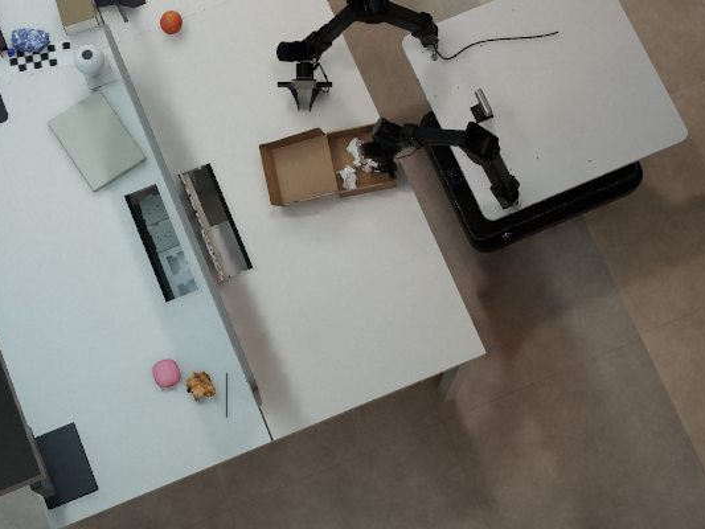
Distance of the white vase at pixel (x=93, y=60) from the lens (feet)? A rough figure will do. 14
Give the depth of the brown cardboard box at pixel (x=289, y=177) relative to the camera. Report lengths in feet. A rough figure will do. 15
How far off is the checkerboard pattern sheet at pixel (x=64, y=56) from whoever took this picture (feet)? A rough figure will do. 15
